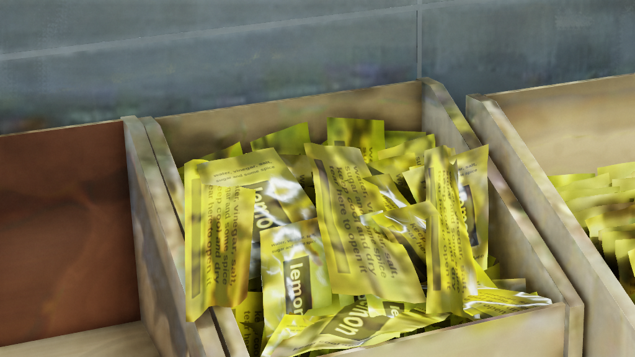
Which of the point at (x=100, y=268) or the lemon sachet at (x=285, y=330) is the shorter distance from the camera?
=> the lemon sachet at (x=285, y=330)
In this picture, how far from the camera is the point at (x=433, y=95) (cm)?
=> 61.9 cm
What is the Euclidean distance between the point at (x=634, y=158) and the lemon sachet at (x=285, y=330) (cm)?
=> 25.8 cm
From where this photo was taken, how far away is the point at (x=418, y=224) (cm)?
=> 53.4 cm
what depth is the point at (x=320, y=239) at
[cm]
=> 53.1 cm
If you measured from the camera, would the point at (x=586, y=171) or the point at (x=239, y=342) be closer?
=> the point at (x=239, y=342)
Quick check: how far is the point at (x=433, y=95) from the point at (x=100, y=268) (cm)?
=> 19.8 cm
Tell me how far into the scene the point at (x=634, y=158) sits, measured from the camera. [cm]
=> 65.3 cm
